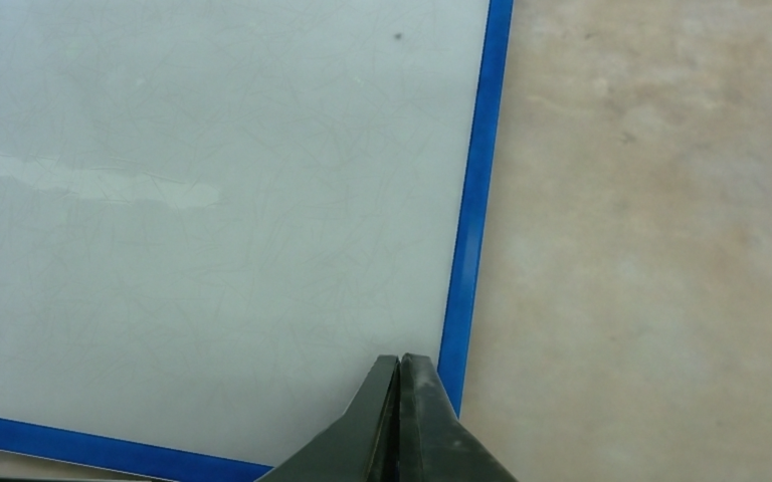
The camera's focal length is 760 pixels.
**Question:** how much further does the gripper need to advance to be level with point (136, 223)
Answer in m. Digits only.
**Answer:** 0.034

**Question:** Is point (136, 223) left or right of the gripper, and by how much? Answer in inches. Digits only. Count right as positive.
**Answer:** -2.4

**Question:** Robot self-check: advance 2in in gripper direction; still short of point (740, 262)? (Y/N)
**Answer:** N

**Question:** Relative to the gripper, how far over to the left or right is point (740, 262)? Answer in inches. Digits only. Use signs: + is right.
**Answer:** 3.0

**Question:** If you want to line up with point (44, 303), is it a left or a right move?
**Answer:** left

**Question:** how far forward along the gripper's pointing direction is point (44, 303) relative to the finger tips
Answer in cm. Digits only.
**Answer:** 1.6

